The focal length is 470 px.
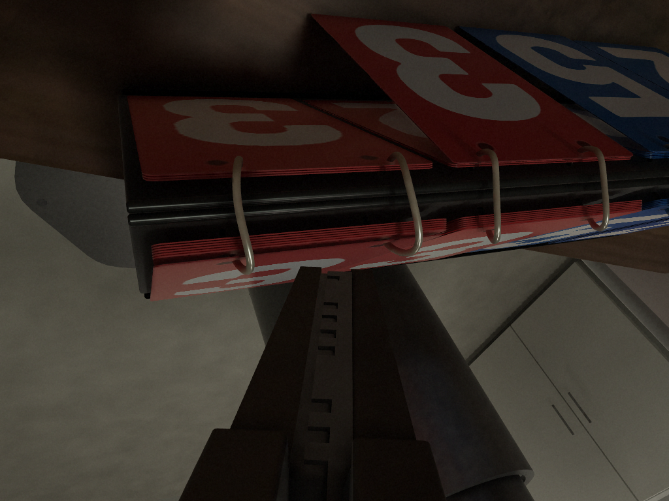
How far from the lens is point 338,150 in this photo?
0.148 m

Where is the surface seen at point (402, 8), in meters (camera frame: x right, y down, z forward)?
(0.036, -0.129, 0.252)

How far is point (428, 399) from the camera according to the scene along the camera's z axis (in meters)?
0.323

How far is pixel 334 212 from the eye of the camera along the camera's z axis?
131 millimetres

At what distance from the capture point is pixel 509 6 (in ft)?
0.896

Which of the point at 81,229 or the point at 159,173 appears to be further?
the point at 81,229

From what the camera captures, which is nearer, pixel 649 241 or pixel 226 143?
pixel 226 143

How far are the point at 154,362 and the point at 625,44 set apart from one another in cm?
162.2

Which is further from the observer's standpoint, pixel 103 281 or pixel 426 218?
pixel 103 281

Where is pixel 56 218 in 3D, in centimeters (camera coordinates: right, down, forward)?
(-40.4, -4.7, 68.8)

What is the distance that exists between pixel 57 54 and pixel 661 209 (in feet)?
0.873

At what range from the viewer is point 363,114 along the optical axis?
224 mm

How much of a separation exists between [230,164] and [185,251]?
0.089 ft

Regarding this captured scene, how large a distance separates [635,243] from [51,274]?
126.7 centimetres

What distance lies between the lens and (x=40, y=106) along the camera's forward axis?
8.80 inches

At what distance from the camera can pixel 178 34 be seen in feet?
0.730

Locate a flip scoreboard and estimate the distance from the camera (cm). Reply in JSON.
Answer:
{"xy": [525, 156], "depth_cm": 15.5}

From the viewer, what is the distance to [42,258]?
1.171 m
